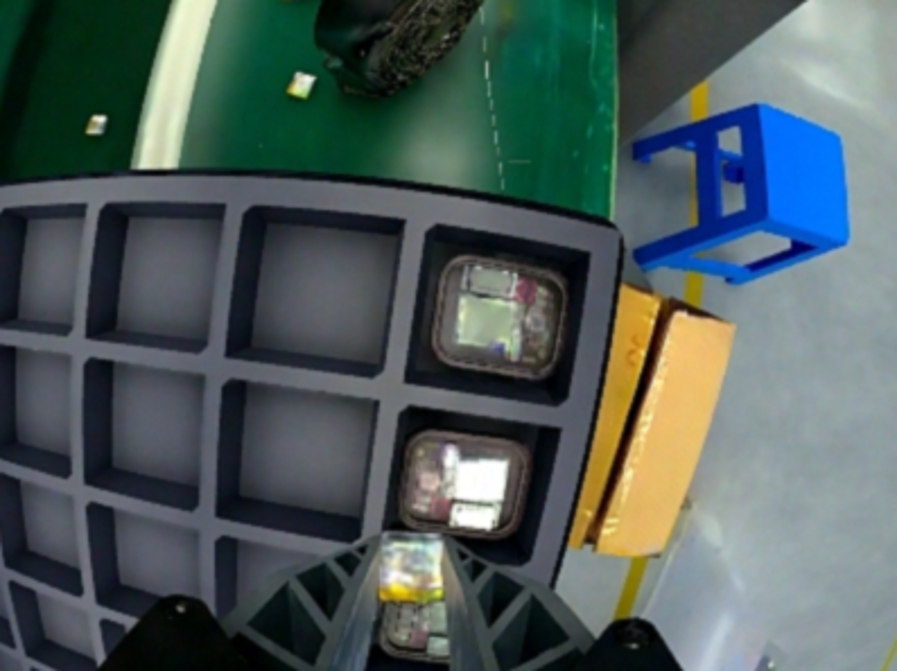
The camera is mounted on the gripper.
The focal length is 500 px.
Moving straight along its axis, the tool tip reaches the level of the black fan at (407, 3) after 15 cm.
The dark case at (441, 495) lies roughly 5 cm from the fingertips.
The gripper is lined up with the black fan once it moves 0 cm to the left and 25 cm up.
